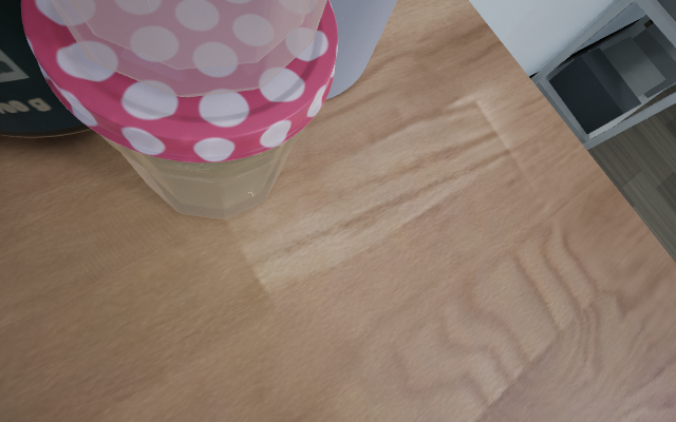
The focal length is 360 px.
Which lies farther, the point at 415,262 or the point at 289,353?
the point at 415,262

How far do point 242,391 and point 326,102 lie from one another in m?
0.162

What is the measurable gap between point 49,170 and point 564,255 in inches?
11.36

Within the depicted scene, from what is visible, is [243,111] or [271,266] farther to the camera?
[271,266]

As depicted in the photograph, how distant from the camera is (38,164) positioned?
0.169m

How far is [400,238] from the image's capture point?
20.4 cm

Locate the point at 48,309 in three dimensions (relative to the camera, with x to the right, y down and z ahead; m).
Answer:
(-0.121, 0.041, 0.152)

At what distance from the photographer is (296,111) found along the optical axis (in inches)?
3.96

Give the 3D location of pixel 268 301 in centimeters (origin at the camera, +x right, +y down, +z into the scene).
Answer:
(-3.3, 4.4, 17.5)

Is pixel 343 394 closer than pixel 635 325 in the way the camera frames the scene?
Yes

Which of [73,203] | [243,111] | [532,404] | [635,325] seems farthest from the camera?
[635,325]

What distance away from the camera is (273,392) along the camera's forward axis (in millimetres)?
163

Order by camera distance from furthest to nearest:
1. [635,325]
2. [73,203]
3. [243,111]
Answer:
1. [635,325]
2. [73,203]
3. [243,111]

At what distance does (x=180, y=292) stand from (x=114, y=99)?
0.103 metres

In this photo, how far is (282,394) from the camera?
16.4cm

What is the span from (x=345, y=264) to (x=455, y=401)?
0.289 feet

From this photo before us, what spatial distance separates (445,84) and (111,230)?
0.219 m

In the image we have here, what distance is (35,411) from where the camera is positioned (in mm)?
140

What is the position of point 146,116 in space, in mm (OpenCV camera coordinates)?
(-47, -23, 89)

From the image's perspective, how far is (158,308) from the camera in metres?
0.162

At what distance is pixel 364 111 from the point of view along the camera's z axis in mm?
226

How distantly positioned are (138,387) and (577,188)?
0.283m

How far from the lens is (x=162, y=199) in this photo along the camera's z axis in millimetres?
178
